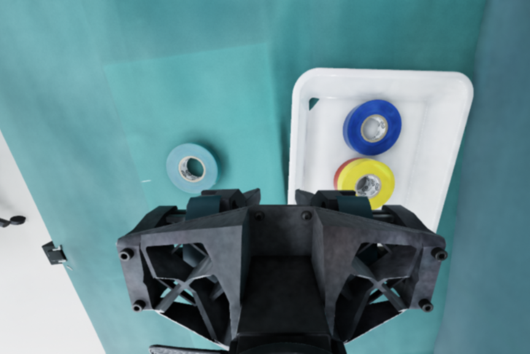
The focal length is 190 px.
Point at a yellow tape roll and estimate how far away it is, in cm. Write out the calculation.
Position in the image: (346, 177)
Endpoints: (345, 167), (391, 194)
Apparent size = √((391 − 345)² + (194 − 167)²) = 53 px
Physical size ≈ 7.7 cm
Distance from the camera = focal length × physical size ÷ apparent size = 190 × 7.7 ÷ 53 = 27.6 cm
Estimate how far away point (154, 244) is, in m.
0.080
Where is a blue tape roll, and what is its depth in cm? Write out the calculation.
Position in the image: (385, 137)
Endpoints: (343, 127), (401, 127)
Apparent size = 401 − 343 = 58 px
Physical size ≈ 7.8 cm
Distance from the camera = focal length × physical size ÷ apparent size = 190 × 7.8 ÷ 58 = 25.6 cm
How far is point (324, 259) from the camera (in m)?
0.065
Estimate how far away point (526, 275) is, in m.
0.254
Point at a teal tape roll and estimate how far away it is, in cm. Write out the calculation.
Position in the image: (176, 157)
Endpoints: (170, 179), (217, 155)
Apparent size = √((217 − 170)² + (179 − 155)²) = 53 px
Physical size ≈ 7.6 cm
Distance from the camera = focal length × physical size ÷ apparent size = 190 × 7.6 ÷ 53 = 27.2 cm
